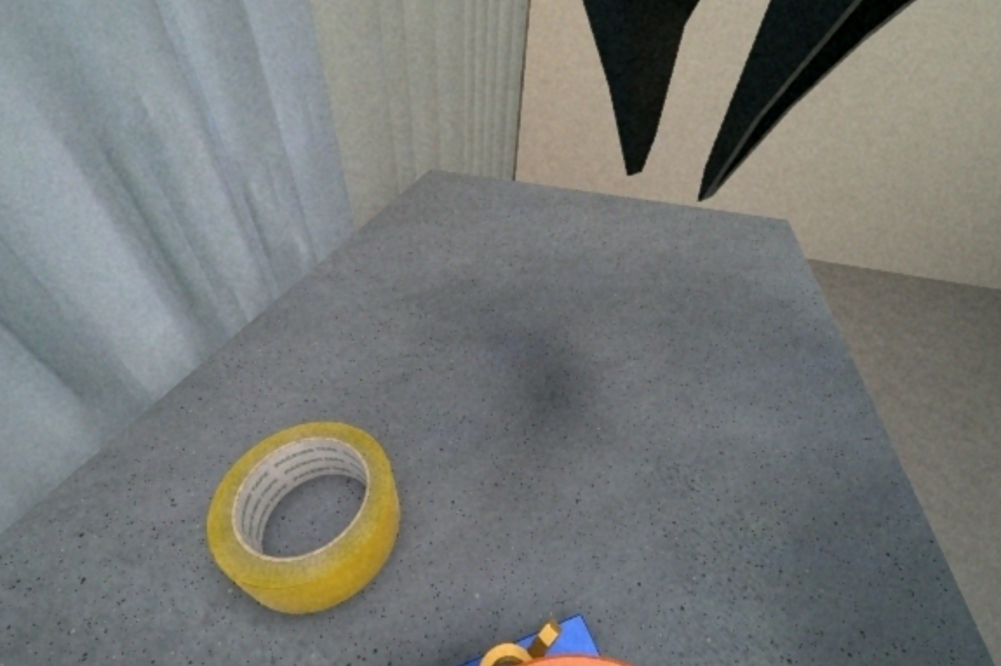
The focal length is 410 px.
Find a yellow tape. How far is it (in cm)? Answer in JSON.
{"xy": [274, 585], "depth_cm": 21.2}
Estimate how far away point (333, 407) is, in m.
0.355
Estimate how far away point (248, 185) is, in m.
0.433
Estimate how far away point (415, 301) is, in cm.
46.6
